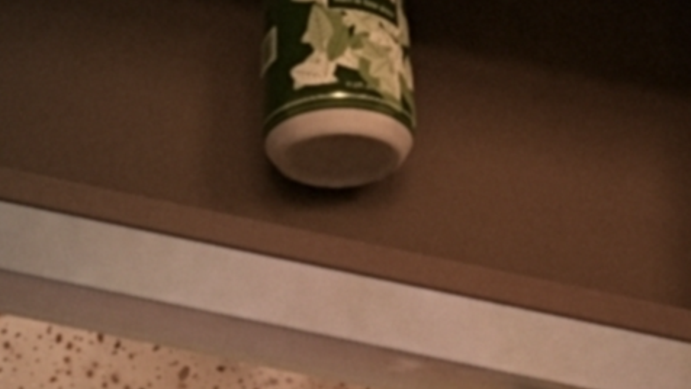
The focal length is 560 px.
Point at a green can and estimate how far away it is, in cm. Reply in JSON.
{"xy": [312, 108], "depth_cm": 21.0}
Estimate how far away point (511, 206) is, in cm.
27.3
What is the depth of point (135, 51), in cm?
28.4
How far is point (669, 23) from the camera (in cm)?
32.2
